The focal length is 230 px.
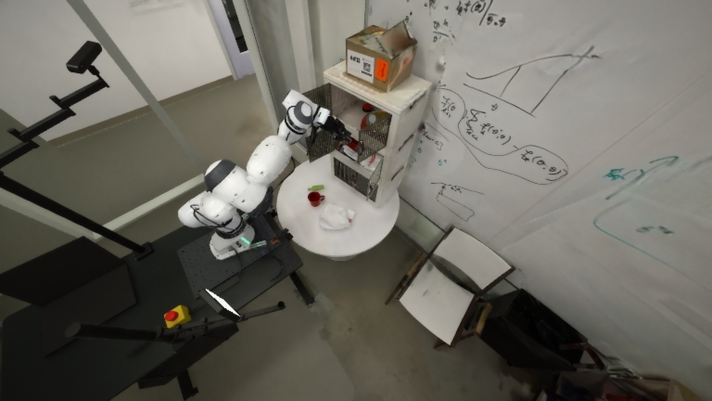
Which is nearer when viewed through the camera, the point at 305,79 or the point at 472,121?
the point at 472,121

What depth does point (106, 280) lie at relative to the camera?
1.115 meters

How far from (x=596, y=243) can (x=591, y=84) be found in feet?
2.340

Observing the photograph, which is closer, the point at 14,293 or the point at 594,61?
the point at 594,61

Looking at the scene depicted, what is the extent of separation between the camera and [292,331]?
6.104 ft

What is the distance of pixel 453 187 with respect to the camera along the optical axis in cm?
146.4

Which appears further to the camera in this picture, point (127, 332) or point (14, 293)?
point (14, 293)

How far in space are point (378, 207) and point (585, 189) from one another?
1.071 m

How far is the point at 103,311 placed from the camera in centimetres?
104.3

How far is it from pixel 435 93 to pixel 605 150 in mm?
717

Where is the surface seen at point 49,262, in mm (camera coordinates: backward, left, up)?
(-983, 1321, -266)

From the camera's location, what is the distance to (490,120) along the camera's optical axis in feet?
3.477

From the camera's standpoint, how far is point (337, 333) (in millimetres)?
1868

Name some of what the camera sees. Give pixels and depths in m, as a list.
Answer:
- white cloth (344, 218): 1.593 m
- brown cardboard box (370, 50): 0.976 m

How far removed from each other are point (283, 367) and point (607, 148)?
2.252 meters

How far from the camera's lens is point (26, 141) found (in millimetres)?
730

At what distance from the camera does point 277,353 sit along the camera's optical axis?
5.830 feet

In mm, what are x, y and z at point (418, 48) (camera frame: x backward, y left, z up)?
(-1111, -305, 739)
